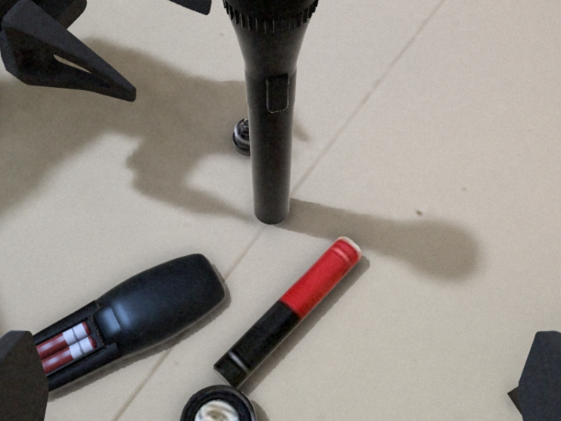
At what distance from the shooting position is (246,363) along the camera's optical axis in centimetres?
43.1

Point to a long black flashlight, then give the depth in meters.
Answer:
[261,17], 0.290 meters

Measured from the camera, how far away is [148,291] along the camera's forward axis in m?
0.45

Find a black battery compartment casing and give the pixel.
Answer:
(151, 315)

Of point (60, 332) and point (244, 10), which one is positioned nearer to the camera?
point (244, 10)

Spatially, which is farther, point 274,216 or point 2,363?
point 274,216

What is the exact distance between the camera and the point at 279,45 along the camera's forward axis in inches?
12.30

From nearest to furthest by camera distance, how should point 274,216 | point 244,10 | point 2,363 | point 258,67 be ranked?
point 2,363, point 244,10, point 258,67, point 274,216

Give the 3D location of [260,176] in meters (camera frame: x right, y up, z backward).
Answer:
(-0.014, 0.023, -0.439)

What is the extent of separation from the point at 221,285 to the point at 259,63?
0.621ft

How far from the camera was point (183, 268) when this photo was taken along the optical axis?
46.4 cm

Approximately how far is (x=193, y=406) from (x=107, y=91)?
20.8cm

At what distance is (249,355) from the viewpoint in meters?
0.43

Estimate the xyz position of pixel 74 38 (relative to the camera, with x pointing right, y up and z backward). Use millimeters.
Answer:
(-117, 97, -369)

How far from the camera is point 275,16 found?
289 millimetres

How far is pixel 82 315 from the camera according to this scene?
453mm

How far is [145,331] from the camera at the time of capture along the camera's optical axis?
0.44 m

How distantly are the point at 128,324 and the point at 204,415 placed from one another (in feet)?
0.26

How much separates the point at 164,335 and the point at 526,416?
1.218 ft
